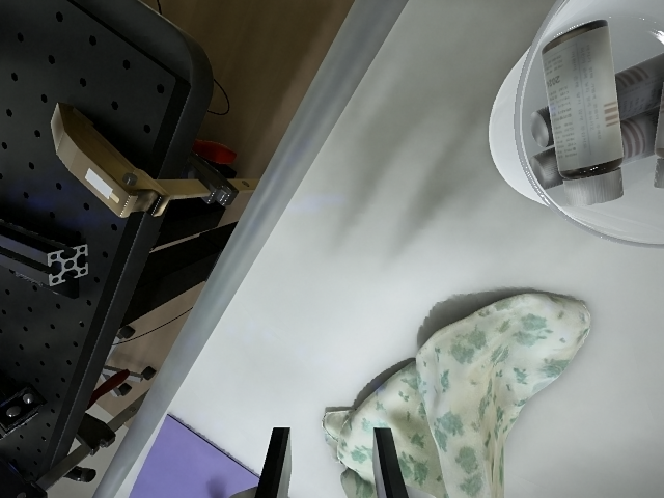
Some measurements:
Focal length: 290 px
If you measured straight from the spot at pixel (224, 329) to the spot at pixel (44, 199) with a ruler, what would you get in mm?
The actual distance between the spot at pixel (224, 329) and the spot at pixel (44, 199) is close to 192 mm.

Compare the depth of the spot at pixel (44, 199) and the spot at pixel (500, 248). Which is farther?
Of the spot at pixel (44, 199) and the spot at pixel (500, 248), the more distant from the viewpoint is the spot at pixel (44, 199).

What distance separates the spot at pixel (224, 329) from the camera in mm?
Seen from the camera, the spot at pixel (224, 329) lies at a depth of 277 mm.

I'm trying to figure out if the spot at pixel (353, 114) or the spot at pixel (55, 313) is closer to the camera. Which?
Between the spot at pixel (353, 114) and the spot at pixel (55, 313), the lens is nearest to the spot at pixel (353, 114).

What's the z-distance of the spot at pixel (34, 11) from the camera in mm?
Seen from the camera, the spot at pixel (34, 11) lies at a depth of 205 mm.

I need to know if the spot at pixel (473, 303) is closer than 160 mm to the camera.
No

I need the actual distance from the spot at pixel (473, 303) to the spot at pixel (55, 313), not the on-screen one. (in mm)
distance from the spot at pixel (473, 303) to the spot at pixel (55, 313) is roughly 389 mm

